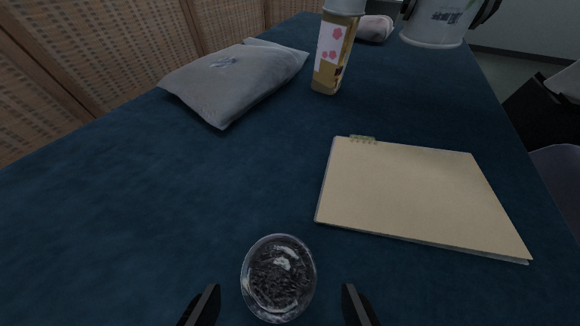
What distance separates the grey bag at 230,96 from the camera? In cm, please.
29.6 cm

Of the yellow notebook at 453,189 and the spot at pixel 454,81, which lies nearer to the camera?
The yellow notebook at 453,189

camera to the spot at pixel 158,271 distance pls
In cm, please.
16.5 cm

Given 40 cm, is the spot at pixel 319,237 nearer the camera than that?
Yes

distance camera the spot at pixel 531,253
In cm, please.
18.4 cm

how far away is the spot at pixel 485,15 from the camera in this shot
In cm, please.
17.4 cm

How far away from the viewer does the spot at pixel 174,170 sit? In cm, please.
23.8 cm

